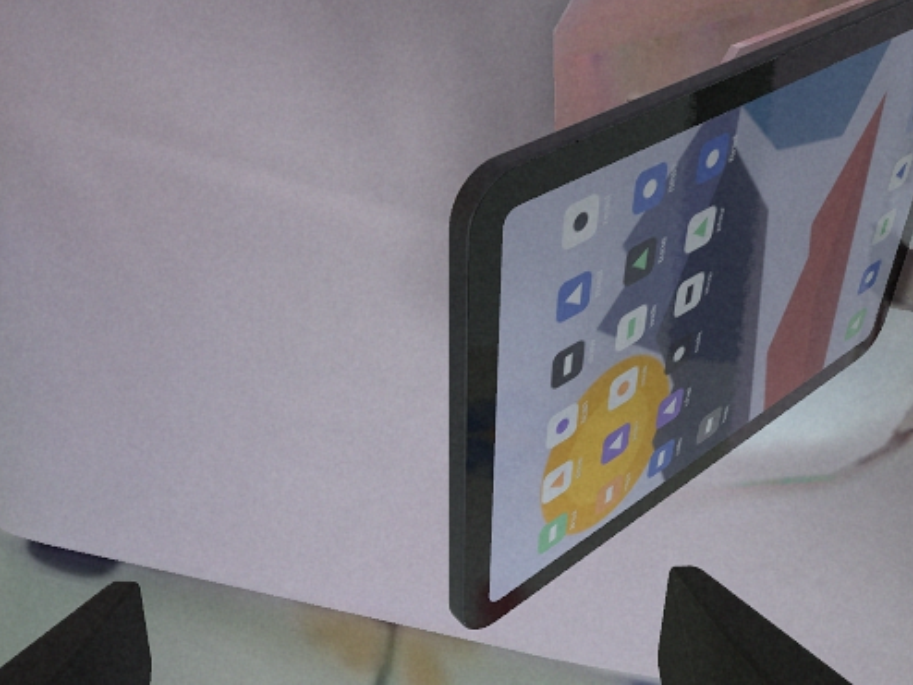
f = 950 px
distance from fingertips to the small tablet at x=577, y=263: 117mm.
lateral correction for the pink tablet stand at x=679, y=37: 86mm right.
gap fingertips the point at x=749, y=412: 229mm.
in-plane offset from the tool axis to the point at x=692, y=174: 66mm right; 10mm up.
the pink tablet stand at x=679, y=37 up/down from approach axis (gripper frame): 25mm up.
left/right shift for the point at x=786, y=144: 97mm right.
